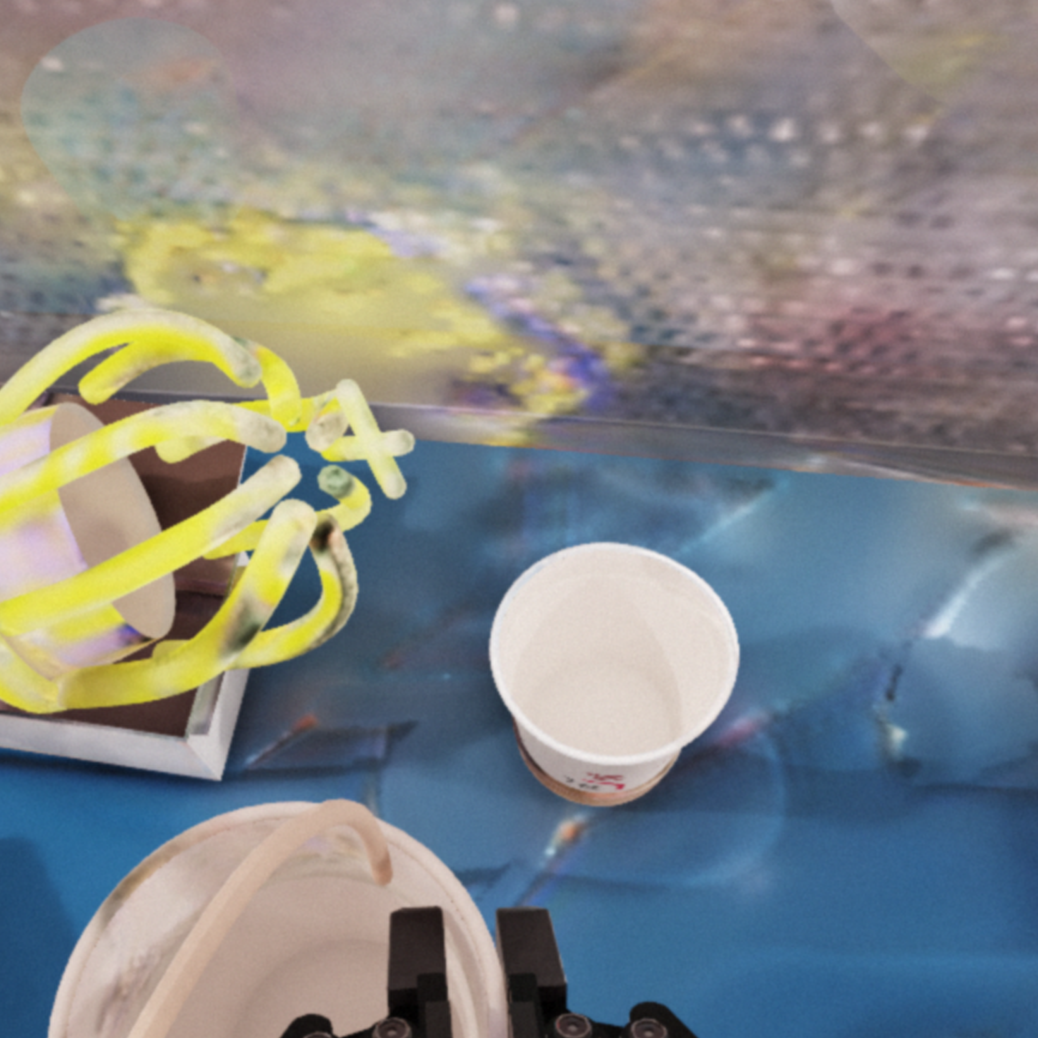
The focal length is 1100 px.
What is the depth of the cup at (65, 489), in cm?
30.9
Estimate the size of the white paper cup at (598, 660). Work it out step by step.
Physical span ≈ 6.8 cm
Opposite edges: (513, 583), (689, 742)
Span in the image = √((689 - 513)² + (742 - 583)²) = 237 px
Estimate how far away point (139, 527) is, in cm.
36.8
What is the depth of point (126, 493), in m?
0.366
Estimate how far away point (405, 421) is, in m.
0.428
